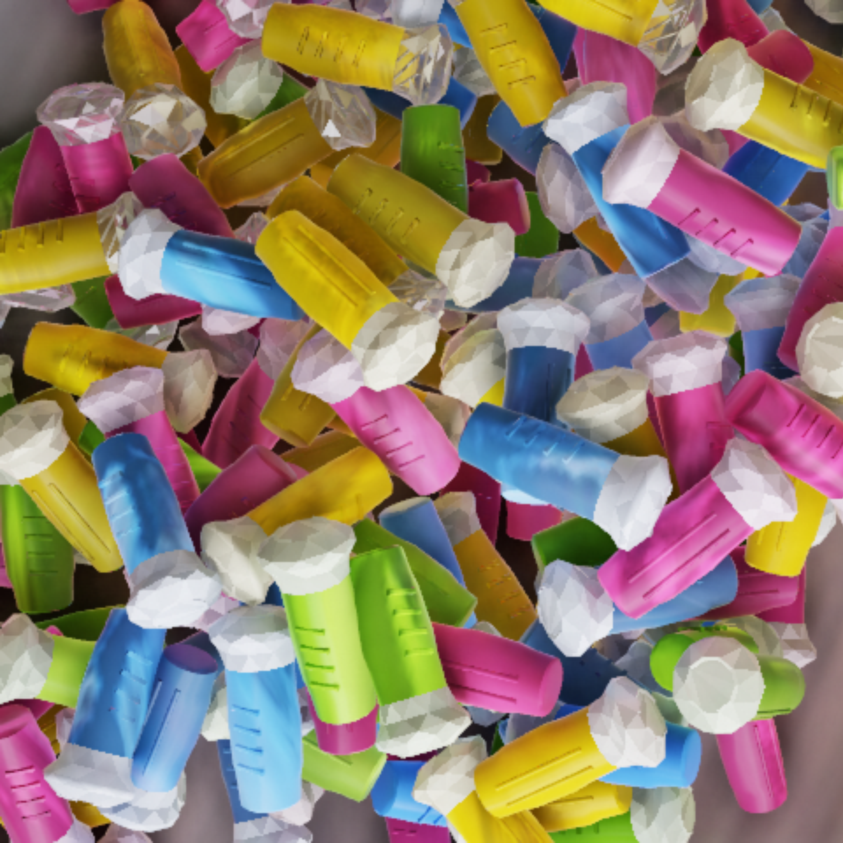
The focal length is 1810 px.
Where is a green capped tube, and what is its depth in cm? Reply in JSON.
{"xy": [399, 610], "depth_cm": 48.1}
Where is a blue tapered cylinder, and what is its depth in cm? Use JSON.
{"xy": [501, 443], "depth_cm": 46.9}
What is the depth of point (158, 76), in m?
0.553
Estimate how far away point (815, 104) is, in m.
0.500
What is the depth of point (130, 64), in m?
0.556
